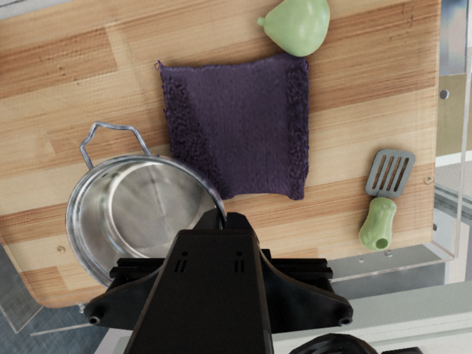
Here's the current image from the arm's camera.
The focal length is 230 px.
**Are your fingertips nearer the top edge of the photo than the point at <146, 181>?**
No

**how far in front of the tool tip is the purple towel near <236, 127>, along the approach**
4.2 cm

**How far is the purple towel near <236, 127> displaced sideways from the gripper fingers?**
Right: 0.7 cm

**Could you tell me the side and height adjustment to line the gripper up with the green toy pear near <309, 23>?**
Right: 4.9 cm and up: 12.0 cm

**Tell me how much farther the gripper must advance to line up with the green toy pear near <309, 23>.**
2.2 cm

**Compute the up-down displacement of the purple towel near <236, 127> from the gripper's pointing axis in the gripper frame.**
Up: 5.9 cm

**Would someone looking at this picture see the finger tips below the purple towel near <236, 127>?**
Yes

